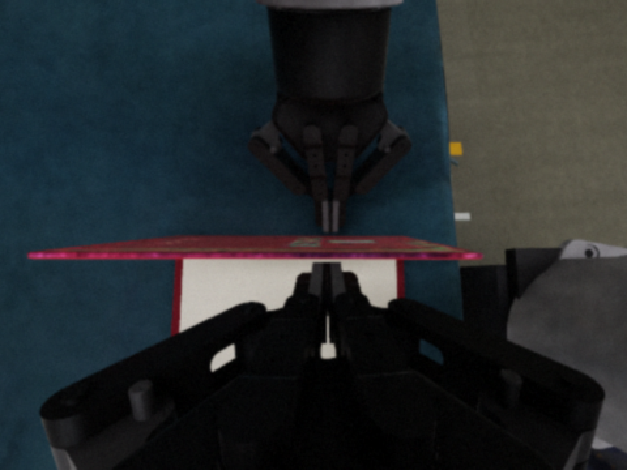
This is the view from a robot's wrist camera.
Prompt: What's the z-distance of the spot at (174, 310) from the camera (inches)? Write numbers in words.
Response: twelve inches

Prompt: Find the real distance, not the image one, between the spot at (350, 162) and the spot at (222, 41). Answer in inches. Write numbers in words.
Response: nine inches

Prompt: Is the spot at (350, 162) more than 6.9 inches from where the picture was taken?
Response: yep

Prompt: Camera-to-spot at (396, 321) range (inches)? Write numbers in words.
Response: four inches

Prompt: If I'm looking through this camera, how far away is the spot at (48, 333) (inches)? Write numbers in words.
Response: twelve inches

